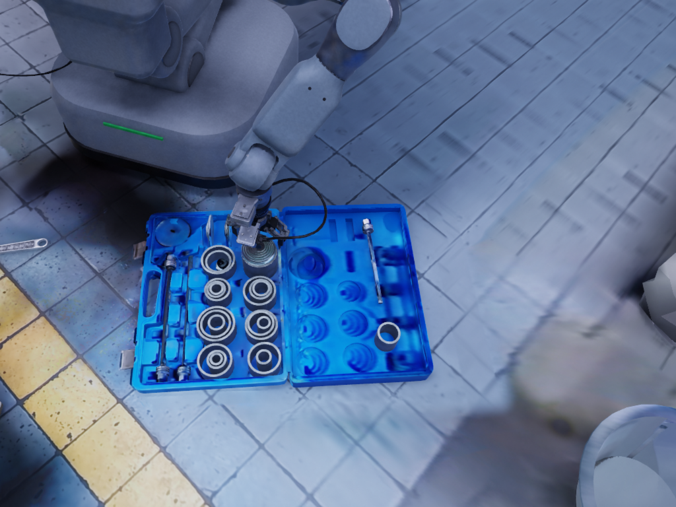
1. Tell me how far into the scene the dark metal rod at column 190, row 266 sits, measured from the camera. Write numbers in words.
five feet
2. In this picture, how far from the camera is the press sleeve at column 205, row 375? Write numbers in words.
four feet
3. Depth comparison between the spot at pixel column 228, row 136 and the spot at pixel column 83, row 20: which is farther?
the spot at pixel column 228, row 136
